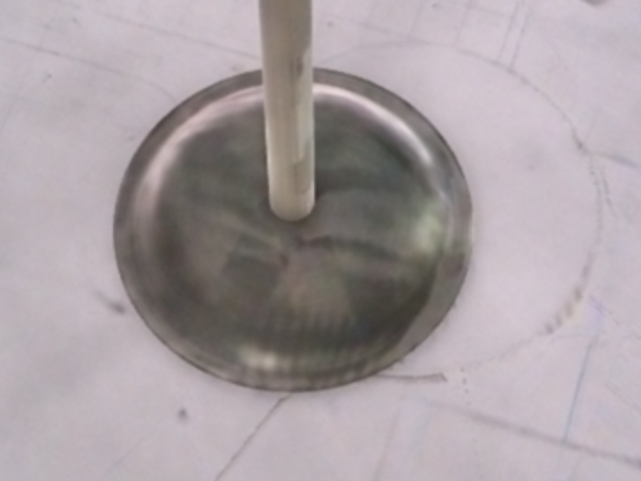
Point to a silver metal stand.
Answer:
(298, 286)

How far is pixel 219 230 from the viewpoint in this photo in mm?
763

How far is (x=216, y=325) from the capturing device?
2.477 feet

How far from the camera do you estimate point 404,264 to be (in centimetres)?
76.2

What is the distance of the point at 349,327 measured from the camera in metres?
0.75

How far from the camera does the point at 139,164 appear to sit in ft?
2.60

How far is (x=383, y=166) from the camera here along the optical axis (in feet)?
2.55

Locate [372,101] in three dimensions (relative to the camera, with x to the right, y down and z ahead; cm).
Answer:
(2.2, -5.9, 80.4)

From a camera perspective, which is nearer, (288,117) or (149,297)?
(288,117)

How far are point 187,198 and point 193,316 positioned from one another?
0.05 meters

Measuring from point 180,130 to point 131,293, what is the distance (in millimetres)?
76

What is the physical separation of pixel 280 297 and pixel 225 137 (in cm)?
7.6

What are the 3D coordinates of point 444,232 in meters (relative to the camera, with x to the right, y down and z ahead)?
(0.051, -0.003, 0.775)

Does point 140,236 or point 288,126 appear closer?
point 288,126

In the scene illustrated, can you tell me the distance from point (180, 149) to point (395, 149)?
0.09 m

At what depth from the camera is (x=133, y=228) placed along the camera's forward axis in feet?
2.56

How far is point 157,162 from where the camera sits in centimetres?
79.0
